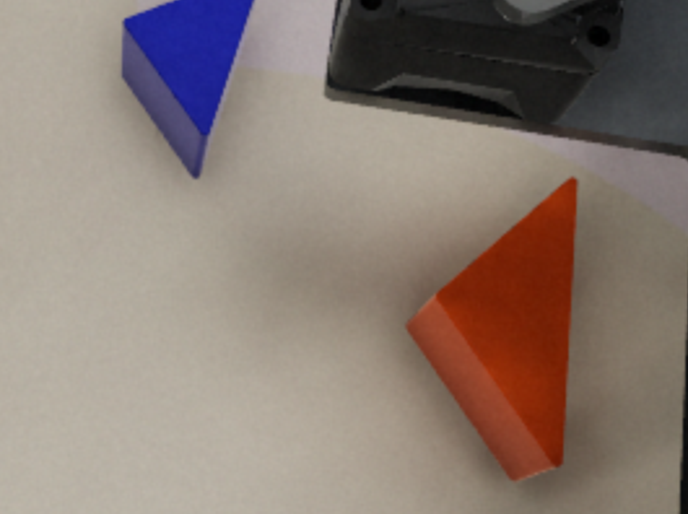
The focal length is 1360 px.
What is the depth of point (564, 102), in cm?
13.5
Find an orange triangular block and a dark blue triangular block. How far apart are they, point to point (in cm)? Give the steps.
Orange triangular block: pixel (471, 343), depth ≈ 24.3 cm
Dark blue triangular block: pixel (183, 50), depth ≈ 26.0 cm
Difference across the image ≈ 7.4 cm
Depth difference = 26.0 - 24.3 = 1.7 cm
Distance = √(difference across the image² + depth difference²) = √(7.4² + 1.7²) = 7.6 cm
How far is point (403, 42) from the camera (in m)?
0.128
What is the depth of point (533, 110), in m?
0.138
